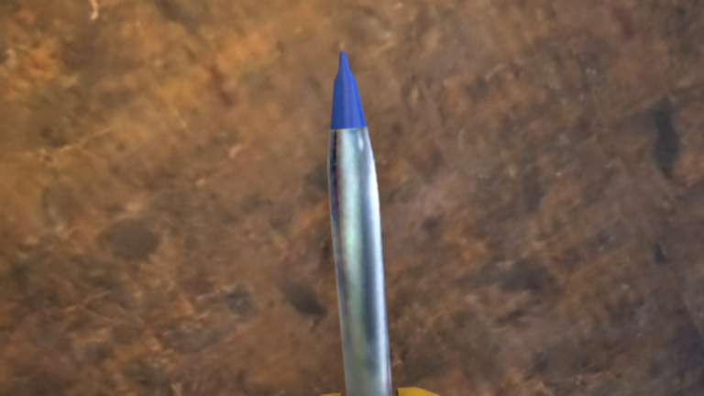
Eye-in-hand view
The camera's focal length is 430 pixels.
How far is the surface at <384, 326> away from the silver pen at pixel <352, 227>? 2.1 centimetres
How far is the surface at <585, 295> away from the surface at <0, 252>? 17.9 centimetres
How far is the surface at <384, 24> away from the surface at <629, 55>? 7.2 centimetres
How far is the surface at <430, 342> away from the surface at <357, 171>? 8.8 centimetres
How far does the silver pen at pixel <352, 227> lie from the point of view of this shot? 7.6 centimetres
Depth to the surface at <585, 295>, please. 14.2 centimetres
